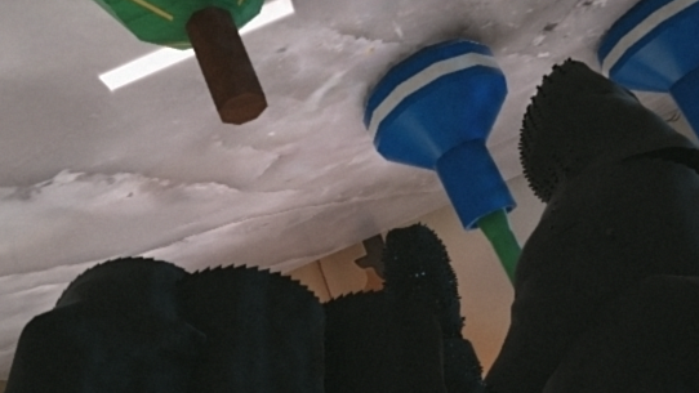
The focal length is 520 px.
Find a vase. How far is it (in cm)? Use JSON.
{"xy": [444, 99], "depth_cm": 27.9}
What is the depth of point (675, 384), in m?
0.042
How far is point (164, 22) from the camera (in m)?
0.129
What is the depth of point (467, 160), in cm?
29.2
